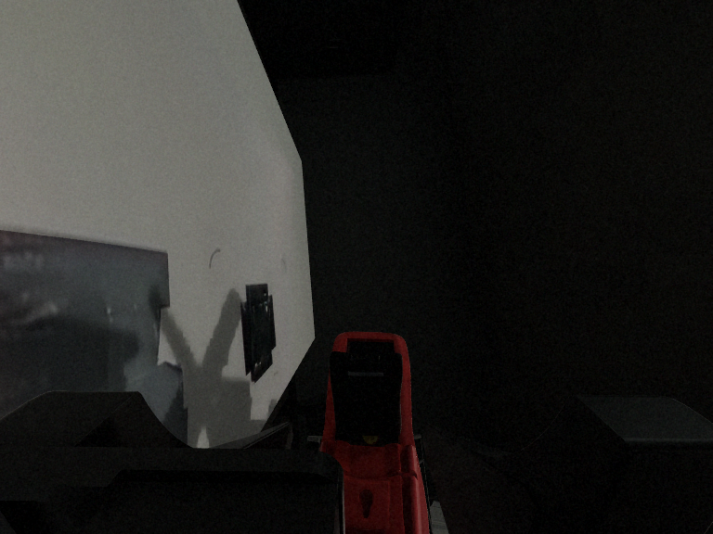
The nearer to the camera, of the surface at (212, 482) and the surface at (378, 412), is the surface at (212, 482).
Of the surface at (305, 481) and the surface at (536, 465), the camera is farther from the surface at (536, 465).
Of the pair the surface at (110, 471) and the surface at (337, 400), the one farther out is the surface at (337, 400).
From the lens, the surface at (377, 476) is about 0.173 m away.
